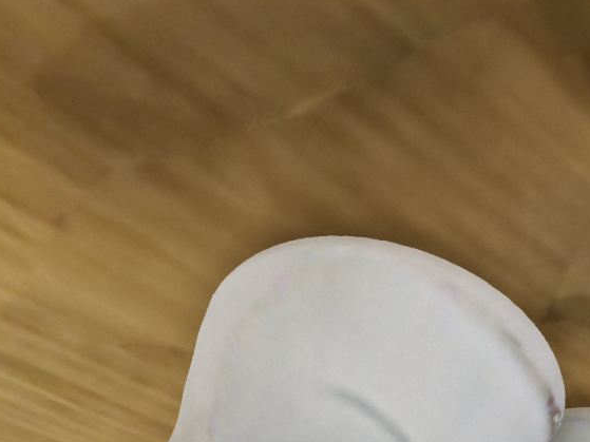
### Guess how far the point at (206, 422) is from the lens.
3.7 inches

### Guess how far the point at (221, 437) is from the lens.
3.6 inches

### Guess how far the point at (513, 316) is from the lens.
3.3 inches

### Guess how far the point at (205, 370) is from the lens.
3.9 inches

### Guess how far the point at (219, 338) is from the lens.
3.8 inches

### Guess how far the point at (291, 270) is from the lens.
3.5 inches

